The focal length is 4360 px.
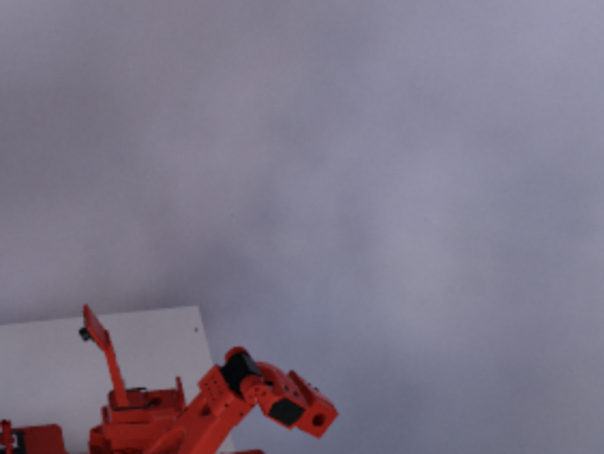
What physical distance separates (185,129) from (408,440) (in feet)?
1.74

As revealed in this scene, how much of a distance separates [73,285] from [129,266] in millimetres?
65

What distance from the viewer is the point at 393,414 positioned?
495.1 centimetres

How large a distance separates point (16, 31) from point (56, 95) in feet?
0.31

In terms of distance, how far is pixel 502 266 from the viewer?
15.897 ft

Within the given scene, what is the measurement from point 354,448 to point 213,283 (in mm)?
304

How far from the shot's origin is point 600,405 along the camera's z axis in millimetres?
4991

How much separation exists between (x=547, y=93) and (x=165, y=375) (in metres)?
0.51

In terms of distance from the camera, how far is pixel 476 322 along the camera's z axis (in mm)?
4888

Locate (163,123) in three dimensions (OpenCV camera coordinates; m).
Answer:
(-0.148, -0.111, 4.654)

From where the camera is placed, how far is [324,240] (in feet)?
15.70

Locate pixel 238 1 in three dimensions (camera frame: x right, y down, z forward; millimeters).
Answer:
(-66, -237, 4574)

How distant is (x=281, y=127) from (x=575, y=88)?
321mm

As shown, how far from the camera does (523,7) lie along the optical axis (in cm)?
463.6

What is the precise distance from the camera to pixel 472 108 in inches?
185.28

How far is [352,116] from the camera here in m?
4.69

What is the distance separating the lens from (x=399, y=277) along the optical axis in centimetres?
483.2

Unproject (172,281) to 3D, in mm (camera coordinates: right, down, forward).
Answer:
(-142, 60, 4786)
